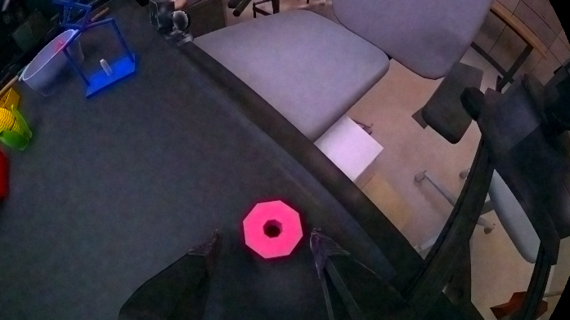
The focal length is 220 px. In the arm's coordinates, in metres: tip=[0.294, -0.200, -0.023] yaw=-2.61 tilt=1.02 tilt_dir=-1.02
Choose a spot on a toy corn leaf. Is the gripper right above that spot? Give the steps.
Toy corn leaf: pixel (22, 143)
Going straight down, the gripper lands at: (266, 237)
Offset right in the image: about -0.341 m
Offset up in the image: about 0.080 m
Image right, in the arm's axes = (cos(yaw), sin(yaw)) = (cos(-2.61), sin(-2.61)) = (-0.862, -0.507)
Image up, in the arm's axes = (-sin(yaw), cos(yaw)) = (0.507, -0.862)
Move = offset right * image right + offset up * image up = -0.341 * (-0.862, -0.507) + 0.080 * (0.507, -0.862) = (0.335, 0.104) m
Target = tip + move = (0.294, -0.200) + (0.335, 0.104) = (0.629, -0.096) m
Length of the move = sqrt(0.335^2 + 0.104^2) = 0.351 m
Lined up (within 0.02 m)? 0.351 >= 0.02, so no
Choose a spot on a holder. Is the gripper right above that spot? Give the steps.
Holder: pixel (127, 68)
Going straight down, the gripper lands at: (266, 237)
Offset right in the image: about -0.175 m
Offset up in the image: about 0.185 m
Image right, in the arm's axes = (cos(yaw), sin(yaw)) = (cos(-2.61), sin(-2.61)) = (-0.862, -0.507)
Image up, in the arm's axes = (-sin(yaw), cos(yaw)) = (0.507, -0.862)
Move = offset right * image right + offset up * image up = -0.175 * (-0.862, -0.507) + 0.185 * (0.507, -0.862) = (0.245, -0.071) m
Target = tip + move = (0.294, -0.200) + (0.245, -0.071) = (0.539, -0.271) m
Length of the move = sqrt(0.245^2 + (-0.071)^2) = 0.255 m
Lined up (within 0.02 m)? 0.255 >= 0.02, so no
